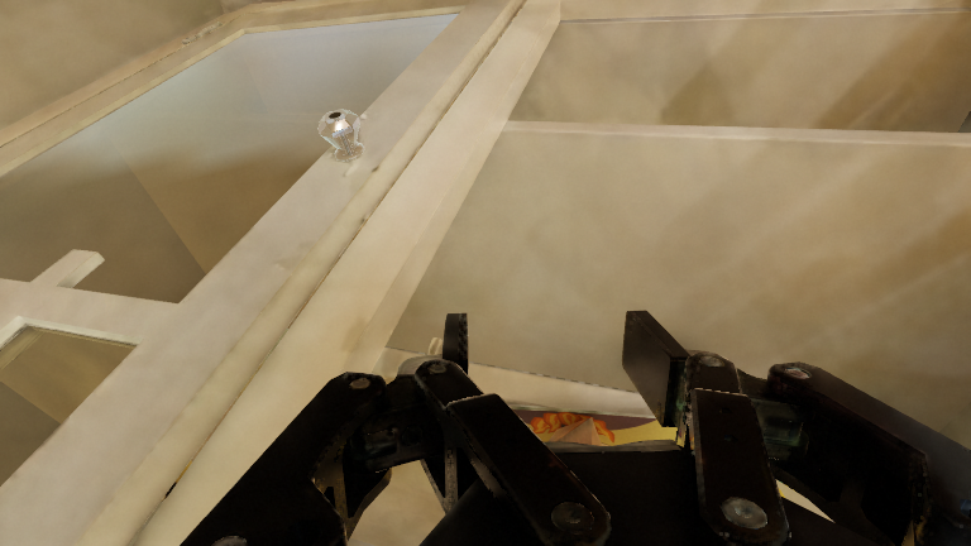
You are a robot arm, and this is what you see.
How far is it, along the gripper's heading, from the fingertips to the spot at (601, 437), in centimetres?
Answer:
Counting only the direction the gripper points, the spot at (601, 437) is ahead of the jaw tips by 5.2 centimetres.
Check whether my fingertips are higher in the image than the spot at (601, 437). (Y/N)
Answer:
Y.
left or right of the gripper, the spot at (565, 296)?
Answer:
Relative to the end effector, the spot at (565, 296) falls on the right.
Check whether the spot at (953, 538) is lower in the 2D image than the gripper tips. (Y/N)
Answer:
Y.
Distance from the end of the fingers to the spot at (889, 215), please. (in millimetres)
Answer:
From the fingertips, the distance to the spot at (889, 215) comes to 412 millimetres.
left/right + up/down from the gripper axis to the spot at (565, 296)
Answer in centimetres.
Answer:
The sideways and vertical offset from the gripper's axis to the spot at (565, 296) is 9.5 centimetres right and 13.1 centimetres down.
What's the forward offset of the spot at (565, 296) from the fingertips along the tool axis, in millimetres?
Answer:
Ignoring sideways offset, the spot at (565, 296) is ahead of the fingertips along the tool axis by 406 millimetres.
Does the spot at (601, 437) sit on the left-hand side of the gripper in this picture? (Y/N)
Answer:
N.
